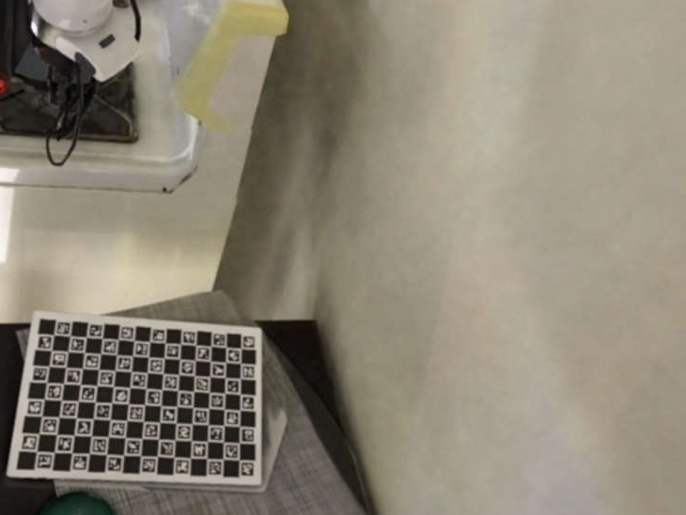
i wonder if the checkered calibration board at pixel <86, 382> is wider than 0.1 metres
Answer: Yes.
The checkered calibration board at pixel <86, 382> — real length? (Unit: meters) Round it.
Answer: 0.30
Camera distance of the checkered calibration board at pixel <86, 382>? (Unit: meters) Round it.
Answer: 0.95
